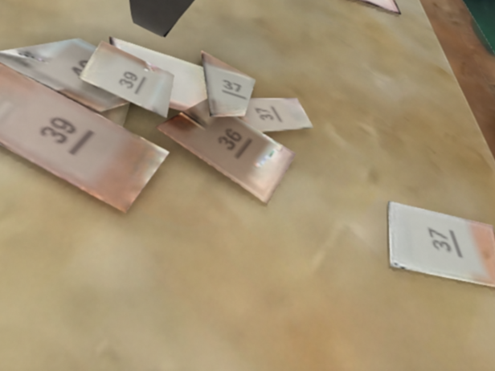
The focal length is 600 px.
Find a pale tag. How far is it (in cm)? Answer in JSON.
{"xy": [114, 75], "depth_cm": 23.1}
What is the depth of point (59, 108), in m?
0.21
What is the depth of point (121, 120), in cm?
22.5
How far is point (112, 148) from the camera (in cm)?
20.9
